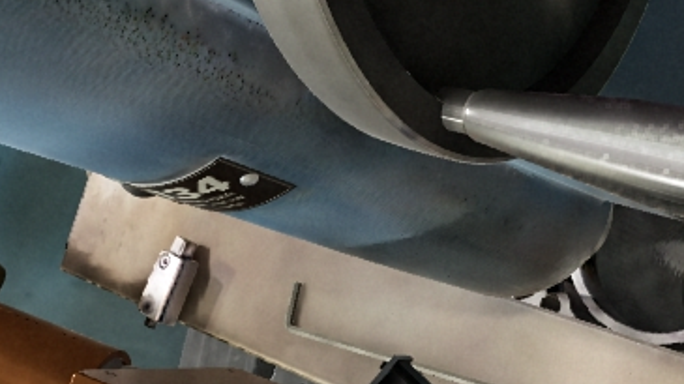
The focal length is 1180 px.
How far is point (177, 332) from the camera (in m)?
1.49
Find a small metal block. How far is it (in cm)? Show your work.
Location: (171, 293)
Edges: (151, 327), (187, 238)
Size in pixels = √((187 − 151)² + (327 − 238)²) = 96 px
Actual size ≈ 5.7 cm
Distance = focal length × actual size / size in pixels = 1180 × 5.7 / 96 = 70.1 cm
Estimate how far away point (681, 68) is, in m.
0.39
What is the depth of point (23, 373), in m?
0.44
